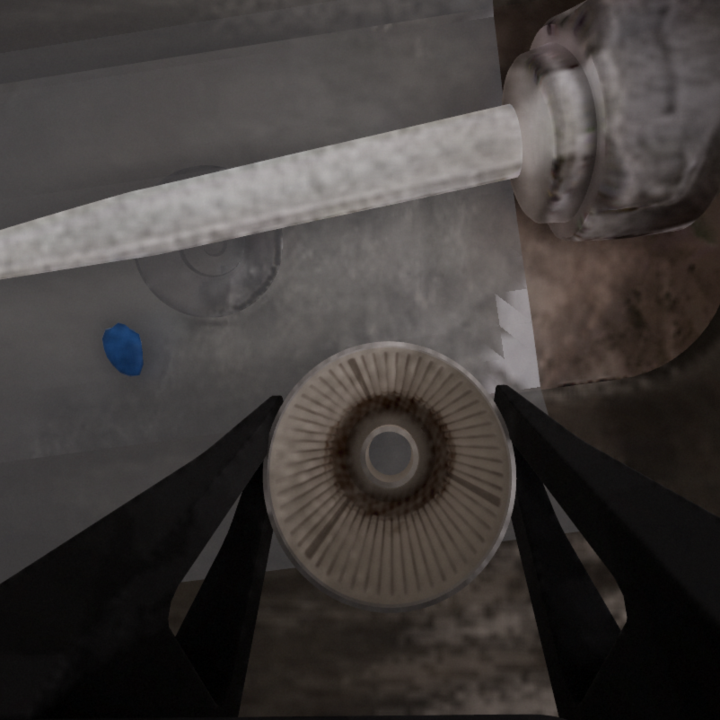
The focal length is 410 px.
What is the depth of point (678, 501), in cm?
6.0
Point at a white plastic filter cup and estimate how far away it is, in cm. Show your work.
Position in the image: (406, 558)
Edges: (263, 477), (515, 477)
Apparent size = 515 − 263 = 252 px
True size ≈ 6.2 cm
Distance = focal length × true size / apparent size = 410 × 6.2 / 252 = 10.1 cm
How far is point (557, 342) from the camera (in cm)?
18.1
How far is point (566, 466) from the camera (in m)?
0.071
